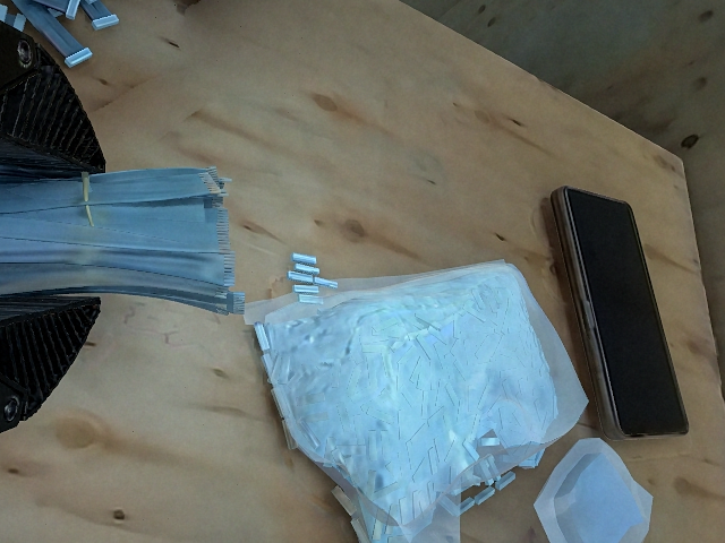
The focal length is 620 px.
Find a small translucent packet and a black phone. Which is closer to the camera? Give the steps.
Small translucent packet: pixel (595, 477), depth ≈ 33.8 cm
Black phone: pixel (615, 346), depth ≈ 39.0 cm
Depths: 33.8 < 39.0
Closer to the camera: small translucent packet
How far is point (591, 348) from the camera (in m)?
0.383
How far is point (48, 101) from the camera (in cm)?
15.4
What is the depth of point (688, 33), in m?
0.589
